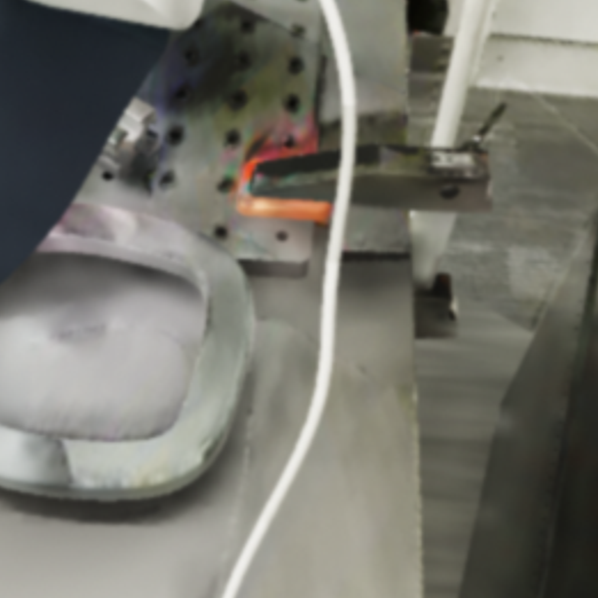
The surface at column 489, row 145 vs the surface at column 74, row 115: is the first one farther from the camera? True or false? True
How much farther from the viewer is the surface at column 250, row 161 than the surface at column 26, row 81? About 4.0 inches further away.
Depth to the surface at column 386, row 569, please. 12.9 inches, roughly.
Tell which is farther away: the surface at column 447, row 198 or the surface at column 541, row 131. Looks like the surface at column 541, row 131.
Roughly how far is the surface at column 26, row 81 from the surface at column 541, row 131 in the actual scene? Estimated: 57.6 inches.
